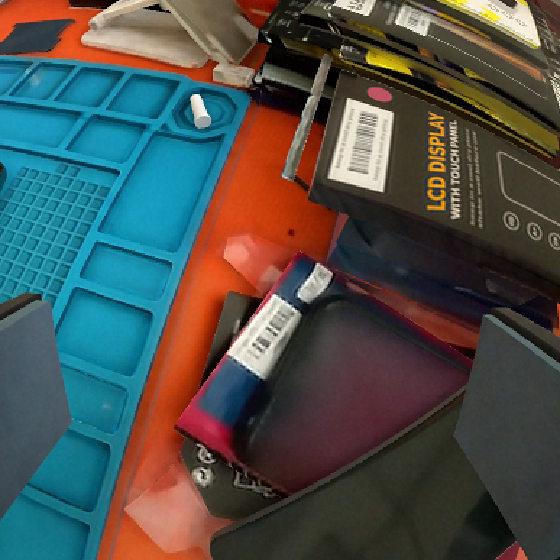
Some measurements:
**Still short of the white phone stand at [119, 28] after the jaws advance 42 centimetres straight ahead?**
nope

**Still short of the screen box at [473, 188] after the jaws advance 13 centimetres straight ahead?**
nope

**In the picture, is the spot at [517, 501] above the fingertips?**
nope

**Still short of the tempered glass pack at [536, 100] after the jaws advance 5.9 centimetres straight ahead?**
yep

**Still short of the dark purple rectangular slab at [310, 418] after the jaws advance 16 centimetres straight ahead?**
nope

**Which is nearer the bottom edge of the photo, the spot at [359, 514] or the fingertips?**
the spot at [359, 514]

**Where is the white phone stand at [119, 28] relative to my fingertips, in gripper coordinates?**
left: 12.0 centimetres, then up: 16.7 centimetres, then forward: 22.9 centimetres

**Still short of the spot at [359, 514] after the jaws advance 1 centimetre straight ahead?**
yep

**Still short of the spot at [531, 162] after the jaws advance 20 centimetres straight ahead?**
nope

